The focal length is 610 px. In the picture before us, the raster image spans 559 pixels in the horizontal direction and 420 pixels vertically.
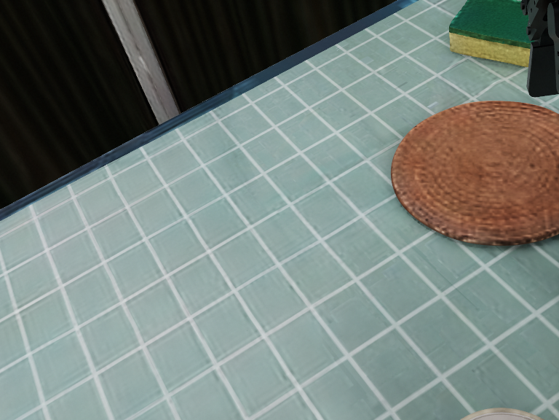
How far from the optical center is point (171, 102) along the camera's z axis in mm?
1273

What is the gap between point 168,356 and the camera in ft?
1.44

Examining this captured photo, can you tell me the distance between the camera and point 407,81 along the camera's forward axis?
587mm

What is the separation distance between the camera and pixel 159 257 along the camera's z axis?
1.653 ft

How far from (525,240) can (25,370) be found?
37.6 centimetres

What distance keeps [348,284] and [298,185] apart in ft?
0.37

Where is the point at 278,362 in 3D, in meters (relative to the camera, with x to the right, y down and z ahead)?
(-0.001, 0.104, 0.417)

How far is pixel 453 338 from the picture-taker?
40.2 cm

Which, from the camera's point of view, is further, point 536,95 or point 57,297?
point 57,297

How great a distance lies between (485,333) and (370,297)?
81 mm

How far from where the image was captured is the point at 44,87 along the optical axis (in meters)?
1.10

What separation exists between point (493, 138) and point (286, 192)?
6.95 inches

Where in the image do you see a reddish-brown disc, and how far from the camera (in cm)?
(457,196), 47.1 cm

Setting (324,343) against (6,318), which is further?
(6,318)

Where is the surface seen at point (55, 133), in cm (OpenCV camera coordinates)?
(-42.0, -14.4, 115.2)

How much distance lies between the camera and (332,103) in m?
0.59

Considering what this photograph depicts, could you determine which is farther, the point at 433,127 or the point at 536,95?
the point at 433,127

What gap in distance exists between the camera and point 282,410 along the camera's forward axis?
394 mm
